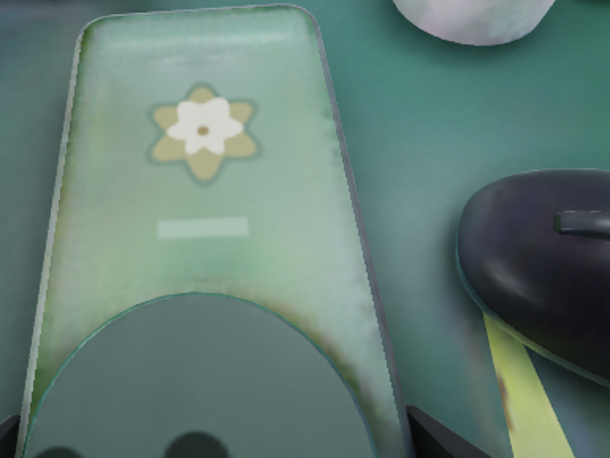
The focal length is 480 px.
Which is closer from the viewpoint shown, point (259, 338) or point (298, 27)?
point (259, 338)

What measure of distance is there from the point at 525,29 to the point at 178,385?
0.171m

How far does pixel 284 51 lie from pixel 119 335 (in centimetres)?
9.0

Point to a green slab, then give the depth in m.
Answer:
(240, 390), 0.095 m

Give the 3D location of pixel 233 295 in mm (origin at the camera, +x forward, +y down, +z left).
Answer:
(105, 14, 16)

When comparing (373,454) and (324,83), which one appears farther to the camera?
(324,83)

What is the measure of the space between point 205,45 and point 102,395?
98 millimetres

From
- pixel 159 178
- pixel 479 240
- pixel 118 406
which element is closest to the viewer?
pixel 118 406

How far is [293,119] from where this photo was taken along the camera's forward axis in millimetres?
127

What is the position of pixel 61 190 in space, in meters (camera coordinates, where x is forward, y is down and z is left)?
(0.108, -0.009, 0.060)

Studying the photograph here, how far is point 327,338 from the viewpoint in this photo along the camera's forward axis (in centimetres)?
10.4

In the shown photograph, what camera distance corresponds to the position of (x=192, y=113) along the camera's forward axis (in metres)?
0.124

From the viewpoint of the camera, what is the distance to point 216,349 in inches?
3.82

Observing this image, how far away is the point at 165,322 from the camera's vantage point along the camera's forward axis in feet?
0.320

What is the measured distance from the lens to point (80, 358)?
0.300ft

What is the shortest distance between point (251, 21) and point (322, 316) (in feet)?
0.295

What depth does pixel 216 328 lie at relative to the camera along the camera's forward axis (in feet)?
0.324

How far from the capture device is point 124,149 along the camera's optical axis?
11.6 centimetres
